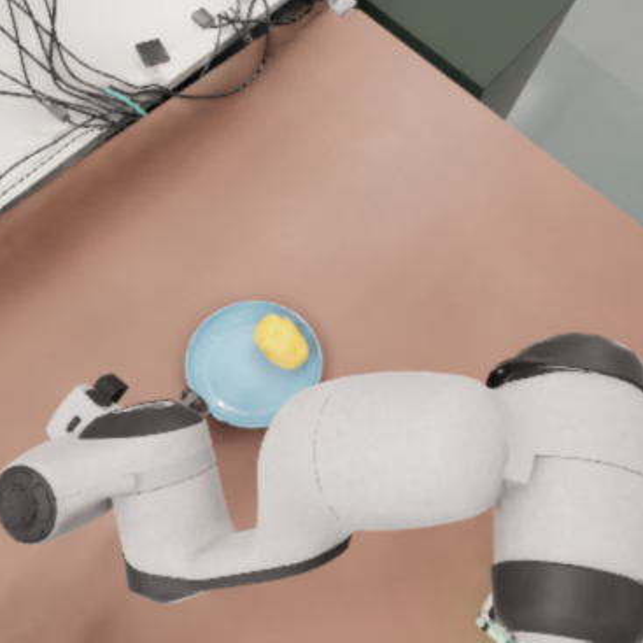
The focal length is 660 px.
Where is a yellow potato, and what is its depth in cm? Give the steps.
Pixel: (286, 353)
Endpoints: (260, 320), (303, 363)
Size in the image = sqrt((303 - 260)**2 + (363 - 320)**2) = 61 px
Real size ~ 9.2 cm
Distance = focal length * real size / size in the image = 660 * 9.2 / 61 = 99.5 cm
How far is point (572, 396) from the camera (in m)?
0.446
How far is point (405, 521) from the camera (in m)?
0.427
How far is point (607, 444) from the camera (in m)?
0.428
